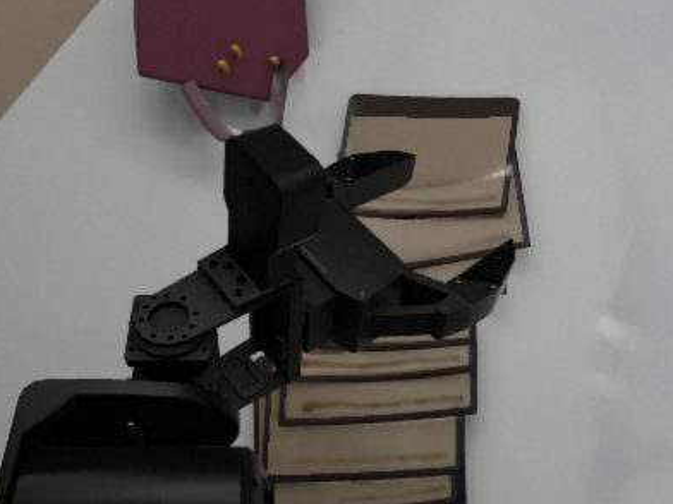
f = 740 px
Operator: I need the actual distance from the beige panel at (330, 499) to the point at (182, 324), not the on-screen one. Measure in centimeters.
Robot: 31.8
Operator: I need the actual distance from the point at (174, 28) to the point at (296, 225), not the on-screen one. Measure in centimeters.
Robot: 51.3
Operator: I need the actual distance from the point at (296, 31) to the point at (43, 451), not the on-screen one. Measure in centimeters.
Robot: 61.6
Operator: I need the actual distance from the point at (373, 486) to the point at (339, 379), not the on-screen one. Measure in centimeters.
Robot: 10.4
Operator: The point at (43, 451) further away than the beige panel at (330, 499)? Yes or no?
Robot: no
Operator: What's the camera-distance offset of the point at (339, 379) beyond the point at (296, 225)? Measure in centimeters.
Robot: 32.4
Operator: The point at (174, 28) vs the point at (373, 486), which is nearer the lens?
Robot: point at (373, 486)
Operator: whether the point at (182, 324) is farther from the viewer than the point at (296, 31)
Yes or no?
Robot: no
